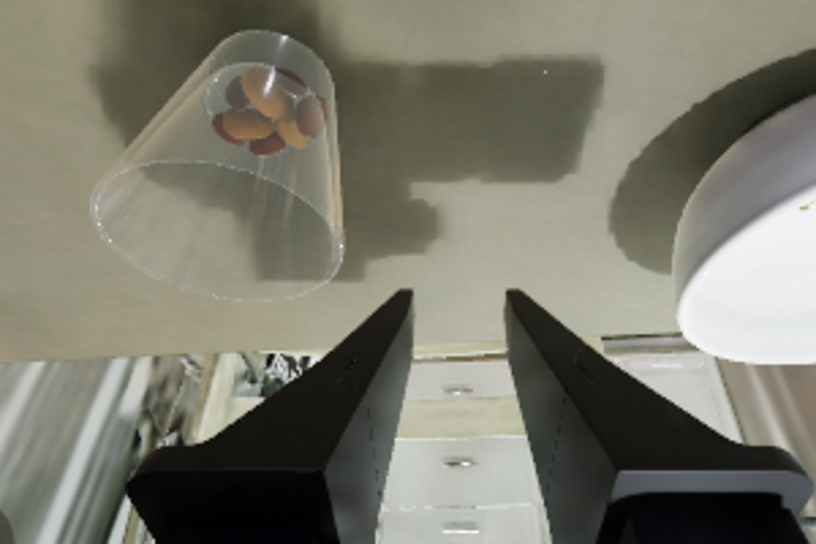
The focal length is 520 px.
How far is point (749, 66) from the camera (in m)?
0.216
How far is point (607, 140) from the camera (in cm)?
24.6
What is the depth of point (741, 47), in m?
0.208
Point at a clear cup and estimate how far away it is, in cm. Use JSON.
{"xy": [213, 148], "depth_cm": 14.0}
